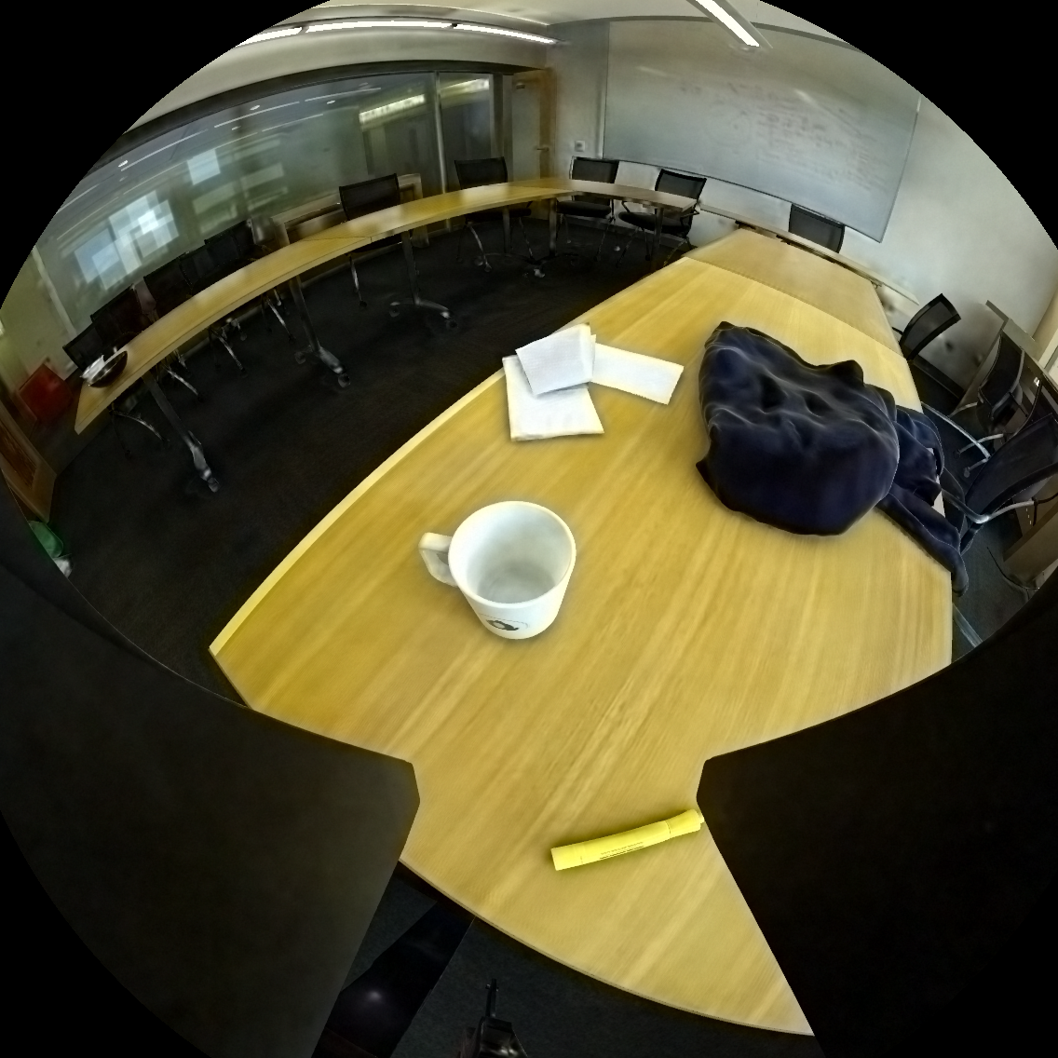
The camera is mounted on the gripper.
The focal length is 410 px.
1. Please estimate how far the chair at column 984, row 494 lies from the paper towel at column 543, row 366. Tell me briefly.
Best guess: 140.0 cm.
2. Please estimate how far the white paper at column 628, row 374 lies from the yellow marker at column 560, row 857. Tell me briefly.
Best guess: 60.7 cm.
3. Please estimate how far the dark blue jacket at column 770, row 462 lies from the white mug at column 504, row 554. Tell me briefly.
Best guess: 31.0 cm.
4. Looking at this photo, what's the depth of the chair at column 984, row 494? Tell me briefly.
About 75.3 cm.
